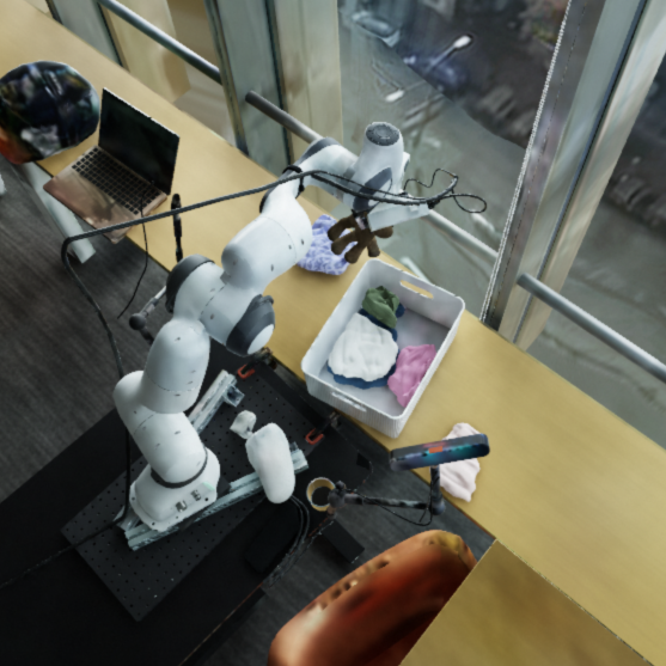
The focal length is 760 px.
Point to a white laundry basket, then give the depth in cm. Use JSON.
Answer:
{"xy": [434, 313], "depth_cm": 206.9}

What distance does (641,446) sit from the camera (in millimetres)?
1916

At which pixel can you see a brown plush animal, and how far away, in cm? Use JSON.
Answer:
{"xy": [336, 233], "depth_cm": 195.1}

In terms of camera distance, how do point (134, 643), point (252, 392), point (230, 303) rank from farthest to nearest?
point (252, 392)
point (134, 643)
point (230, 303)

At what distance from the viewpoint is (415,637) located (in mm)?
2016

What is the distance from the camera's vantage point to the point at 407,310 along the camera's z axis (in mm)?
2119

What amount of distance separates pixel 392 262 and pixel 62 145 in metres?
1.121

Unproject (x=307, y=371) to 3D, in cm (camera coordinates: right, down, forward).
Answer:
(-6.4, 9.8, 195.0)

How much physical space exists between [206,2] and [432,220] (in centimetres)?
83.3

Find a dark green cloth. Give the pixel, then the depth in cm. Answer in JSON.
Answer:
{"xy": [378, 309], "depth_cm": 200.9}

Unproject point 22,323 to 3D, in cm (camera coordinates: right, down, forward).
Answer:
(-123.2, -3.8, 302.2)

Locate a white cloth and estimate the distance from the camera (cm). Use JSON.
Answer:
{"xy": [373, 355], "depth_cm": 198.7}

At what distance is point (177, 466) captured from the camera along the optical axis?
1.473 meters

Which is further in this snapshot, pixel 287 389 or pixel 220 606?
pixel 287 389

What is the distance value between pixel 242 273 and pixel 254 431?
0.727 metres

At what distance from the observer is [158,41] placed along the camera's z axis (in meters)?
2.423

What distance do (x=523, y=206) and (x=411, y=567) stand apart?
0.897 m

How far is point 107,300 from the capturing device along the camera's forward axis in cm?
305.4

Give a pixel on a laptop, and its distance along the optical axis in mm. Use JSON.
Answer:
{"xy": [91, 191], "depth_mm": 2346}

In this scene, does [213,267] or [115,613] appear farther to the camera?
[115,613]

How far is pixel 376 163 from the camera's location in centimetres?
149.8

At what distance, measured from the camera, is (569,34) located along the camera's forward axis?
126.1 cm
